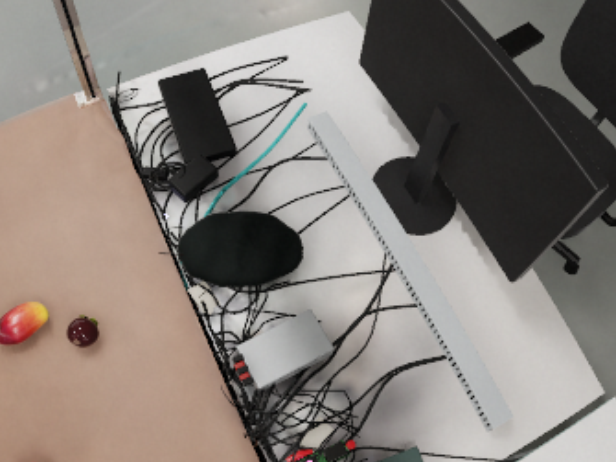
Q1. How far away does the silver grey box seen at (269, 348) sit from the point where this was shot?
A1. About 110.7 cm

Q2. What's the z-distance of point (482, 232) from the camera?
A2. About 114.0 cm

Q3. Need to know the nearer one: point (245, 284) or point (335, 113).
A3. Point (245, 284)

